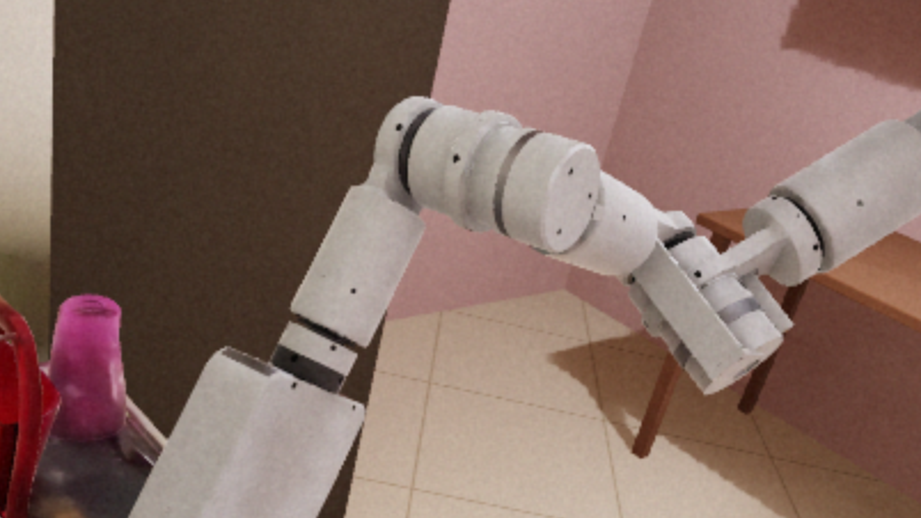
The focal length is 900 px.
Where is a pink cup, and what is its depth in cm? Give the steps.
Pixel: (88, 324)
Endpoints: (87, 296), (87, 439)
Size in pixels = 439 − 296 = 143 px
Real size ≈ 13.6 cm
Distance = focal length × real size / size in pixels = 900 × 13.6 / 143 = 85.6 cm
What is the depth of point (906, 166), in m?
0.80
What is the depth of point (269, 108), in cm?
111.2
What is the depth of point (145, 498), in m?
0.49
